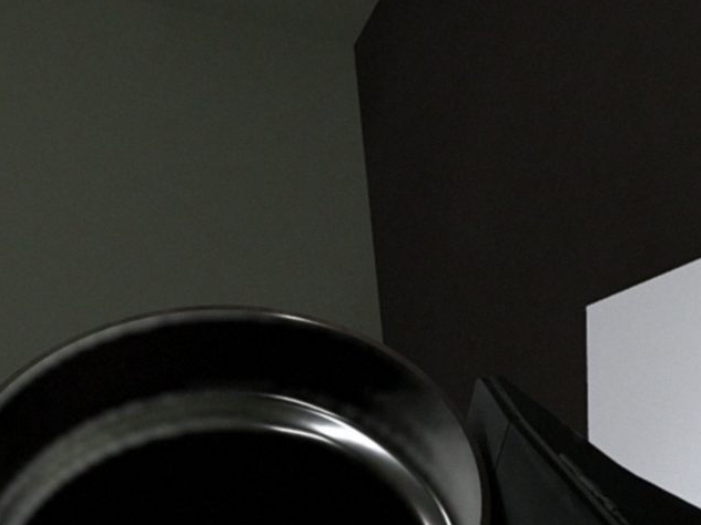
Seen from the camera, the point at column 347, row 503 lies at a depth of 18.7 cm.
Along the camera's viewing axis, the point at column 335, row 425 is 16.0 cm out.
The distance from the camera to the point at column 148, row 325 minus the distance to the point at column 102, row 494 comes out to -2.7 cm.
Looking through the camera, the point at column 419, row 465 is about 15.3 cm away.
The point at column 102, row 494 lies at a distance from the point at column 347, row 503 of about 3.7 cm.
